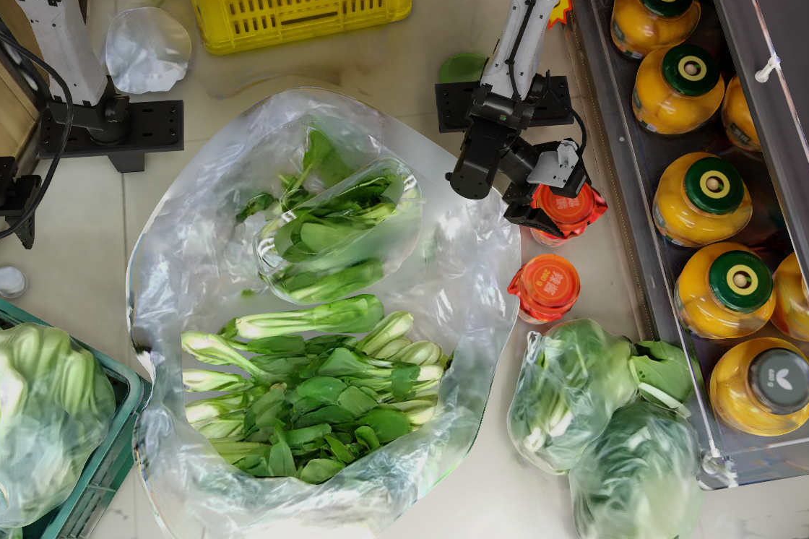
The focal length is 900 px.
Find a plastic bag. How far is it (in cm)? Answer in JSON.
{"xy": [165, 45], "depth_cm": 150.1}
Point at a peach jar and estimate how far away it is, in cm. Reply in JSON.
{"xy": [744, 298], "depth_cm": 118.7}
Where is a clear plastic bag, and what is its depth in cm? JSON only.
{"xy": [353, 266], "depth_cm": 128.1}
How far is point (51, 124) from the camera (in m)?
1.342
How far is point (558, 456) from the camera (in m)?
1.219
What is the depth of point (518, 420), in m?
1.264
